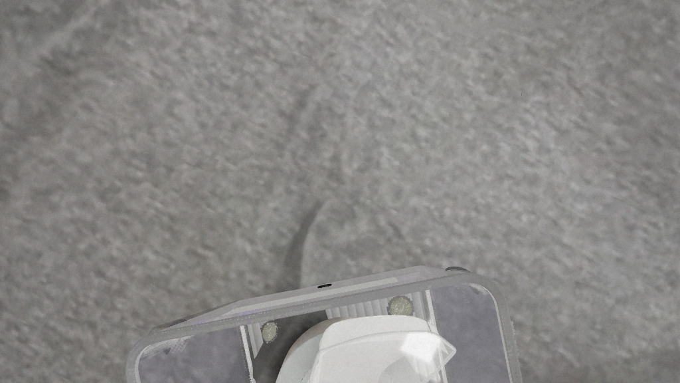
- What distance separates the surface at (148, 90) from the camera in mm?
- 217 mm from the camera.
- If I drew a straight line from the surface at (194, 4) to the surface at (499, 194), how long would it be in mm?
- It comes to 143 mm.
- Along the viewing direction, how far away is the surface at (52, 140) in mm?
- Depth: 218 mm.
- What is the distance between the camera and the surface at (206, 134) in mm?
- It's about 215 mm away.
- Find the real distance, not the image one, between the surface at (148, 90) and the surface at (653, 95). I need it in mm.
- About 199 mm, straight-line.
